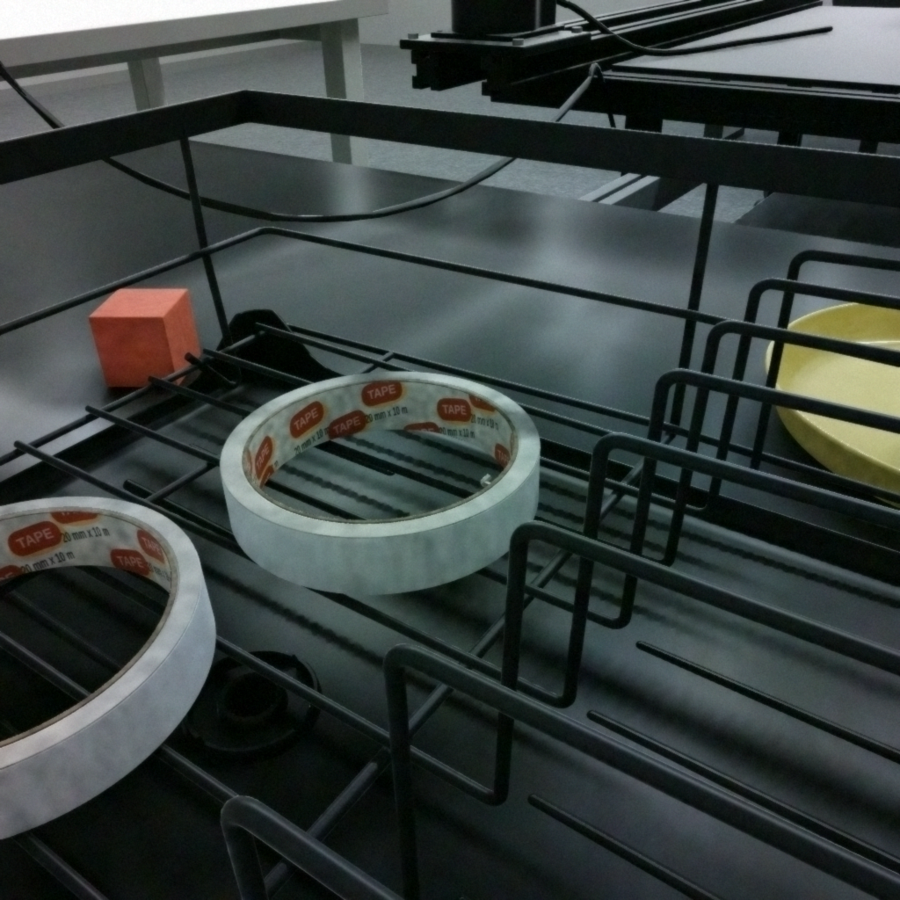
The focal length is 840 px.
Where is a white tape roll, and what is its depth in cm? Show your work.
Location: (474, 527)
Endpoints: (222, 483), (538, 483)
Size in the image = 538 - 222 = 316 px
Real size ~ 8.5 cm
Distance from the camera = focal length * real size / size in the image = 840 * 8.5 / 316 = 22.6 cm
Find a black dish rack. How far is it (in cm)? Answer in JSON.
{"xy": [384, 748], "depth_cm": 18.1}
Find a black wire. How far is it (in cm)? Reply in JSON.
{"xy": [632, 47], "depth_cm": 78.8}
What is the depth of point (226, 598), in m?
0.26
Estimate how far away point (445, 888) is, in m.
0.18
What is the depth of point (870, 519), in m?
0.12
